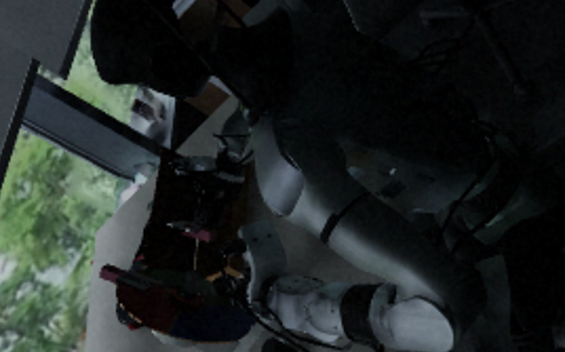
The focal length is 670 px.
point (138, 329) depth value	132.9 cm.
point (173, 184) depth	128.1 cm.
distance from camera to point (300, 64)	73.0 cm.
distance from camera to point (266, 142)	69.1 cm.
